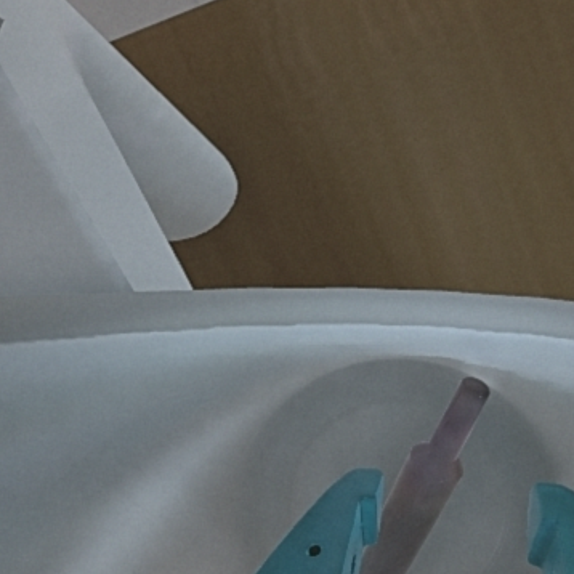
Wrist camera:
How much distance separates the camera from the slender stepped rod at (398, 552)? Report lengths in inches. 3.6 inches.
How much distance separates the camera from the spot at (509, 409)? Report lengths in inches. 4.3 inches.
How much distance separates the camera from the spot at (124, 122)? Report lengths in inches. 2.4 inches.
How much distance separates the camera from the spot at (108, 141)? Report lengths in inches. 1.7 inches.
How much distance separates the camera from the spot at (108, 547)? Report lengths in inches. 3.0 inches.
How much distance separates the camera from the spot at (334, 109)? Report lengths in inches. 5.3 inches.
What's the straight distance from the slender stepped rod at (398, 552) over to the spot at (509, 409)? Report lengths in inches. 1.8 inches.
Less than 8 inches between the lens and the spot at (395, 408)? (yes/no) Yes.
